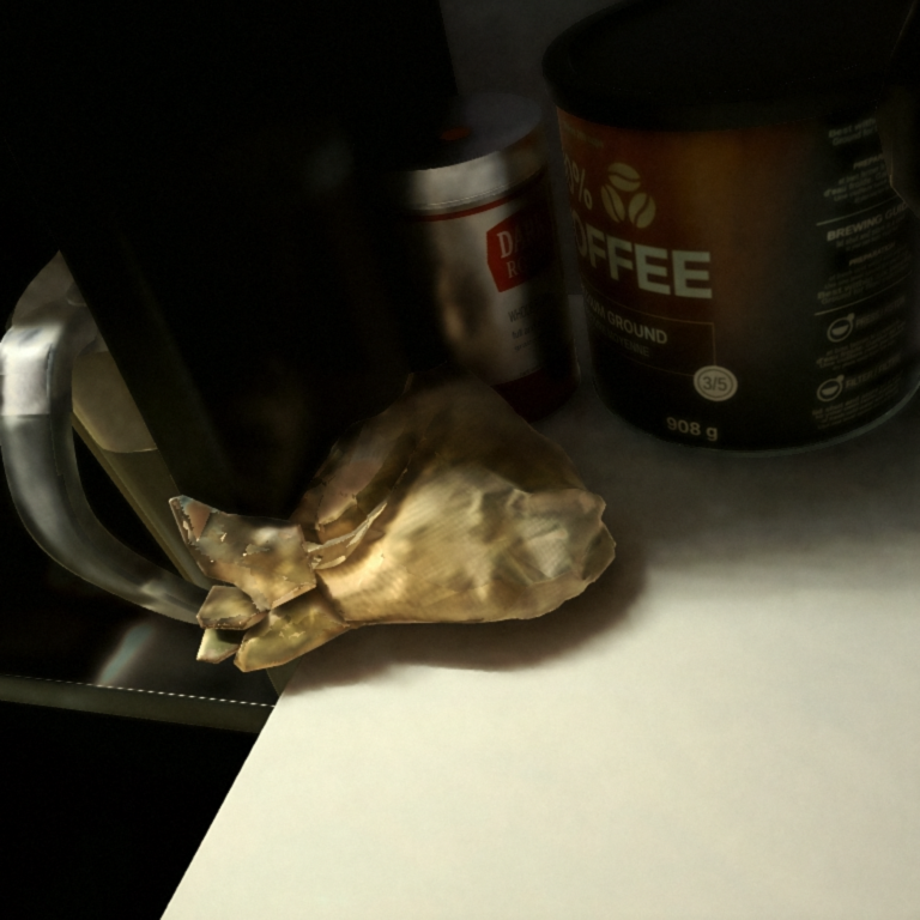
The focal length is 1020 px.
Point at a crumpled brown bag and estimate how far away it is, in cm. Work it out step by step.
Pixel: (442, 477)
Edges: (187, 546), (578, 472)
Size in the image = √((578 − 187)² + (546 − 472)²) = 398 px
True size ≈ 15.6 cm
Distance from the camera = focal length × true size ÷ size in the image = 1020 × 15.6 ÷ 398 = 40.0 cm
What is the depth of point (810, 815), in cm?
32.1
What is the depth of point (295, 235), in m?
0.435
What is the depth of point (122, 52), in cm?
32.9
